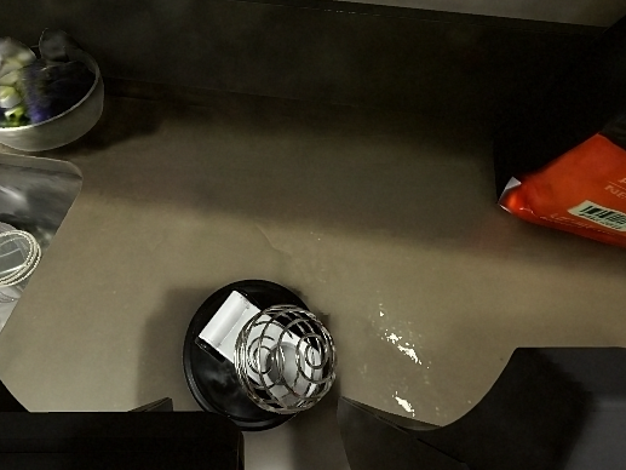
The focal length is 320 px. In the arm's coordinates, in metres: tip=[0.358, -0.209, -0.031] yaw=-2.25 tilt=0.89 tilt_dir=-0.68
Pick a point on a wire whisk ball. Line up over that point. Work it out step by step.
Wire whisk ball: pixel (236, 364)
Going straight down, the gripper lands at: (256, 407)
Offset right in the picture ≈ -0.009 m
Offset up in the picture ≈ 0.018 m
Picture right, in the arm's axes = (cos(yaw), sin(yaw)) = (cos(-2.25), sin(-2.25)) = (-0.628, -0.778)
Picture up, in the arm's axes = (-sin(yaw), cos(yaw)) = (0.778, -0.628)
Move = offset right × picture right + offset up × picture up = -0.009 × (-0.628, -0.778) + 0.018 × (0.778, -0.628) = (0.020, -0.004) m
Target = tip + move = (0.358, -0.209) + (0.020, -0.004) = (0.378, -0.213) m
Distance to move = √(0.020² + (-0.004)²) = 0.02040 m
Lined up before the move (within 0.02 m)? 0.02040 ≥ 0.02, so no
